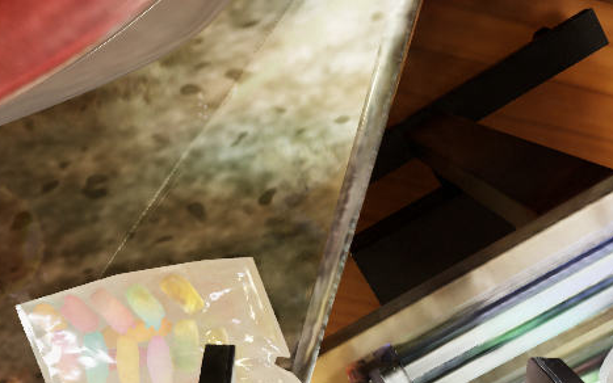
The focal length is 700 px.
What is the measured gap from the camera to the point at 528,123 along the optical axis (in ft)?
4.42

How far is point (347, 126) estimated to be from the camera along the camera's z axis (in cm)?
39.3

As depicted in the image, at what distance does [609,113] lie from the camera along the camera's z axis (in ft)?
4.45

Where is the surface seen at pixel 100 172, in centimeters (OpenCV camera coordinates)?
(-11.6, -1.1, 38.6)

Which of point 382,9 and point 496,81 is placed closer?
point 382,9

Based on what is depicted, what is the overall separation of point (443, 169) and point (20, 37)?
914 mm

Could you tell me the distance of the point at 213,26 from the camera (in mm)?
375

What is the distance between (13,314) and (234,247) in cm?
13.7

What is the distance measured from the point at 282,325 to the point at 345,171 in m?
0.10

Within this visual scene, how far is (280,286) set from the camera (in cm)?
41.0

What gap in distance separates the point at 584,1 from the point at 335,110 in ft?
3.53

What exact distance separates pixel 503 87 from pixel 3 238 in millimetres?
985

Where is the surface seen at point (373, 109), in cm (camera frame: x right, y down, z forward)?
(3.7, -4.5, 39.3)

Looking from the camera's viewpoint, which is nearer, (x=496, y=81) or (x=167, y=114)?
(x=167, y=114)

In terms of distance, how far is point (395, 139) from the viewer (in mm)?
1218

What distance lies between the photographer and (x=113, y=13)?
0.12 meters

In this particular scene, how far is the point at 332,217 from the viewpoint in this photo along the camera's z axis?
0.40 metres

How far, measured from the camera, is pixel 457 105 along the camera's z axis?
121.3 centimetres

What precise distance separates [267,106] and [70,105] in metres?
0.11

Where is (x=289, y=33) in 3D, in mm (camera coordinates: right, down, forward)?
(-10, -85, 379)
